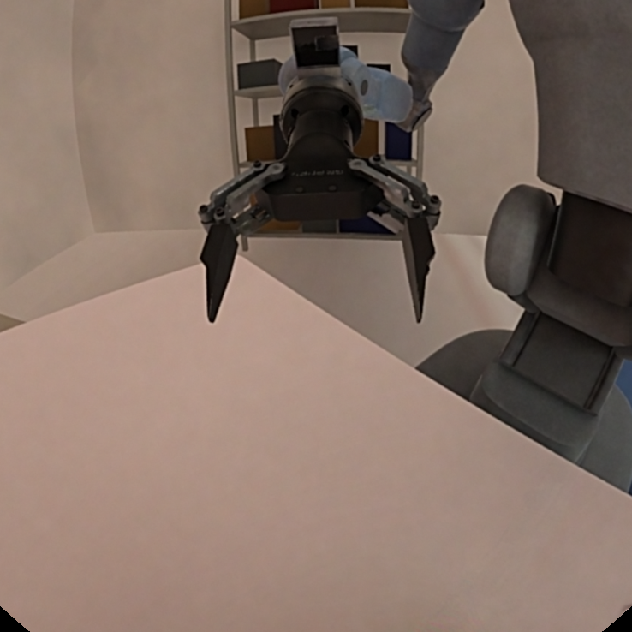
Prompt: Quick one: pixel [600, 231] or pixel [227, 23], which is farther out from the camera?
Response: pixel [227, 23]

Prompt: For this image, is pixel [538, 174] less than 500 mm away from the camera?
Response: yep

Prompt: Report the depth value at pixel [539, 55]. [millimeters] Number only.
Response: 154

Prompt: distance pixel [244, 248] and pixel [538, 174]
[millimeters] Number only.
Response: 1761

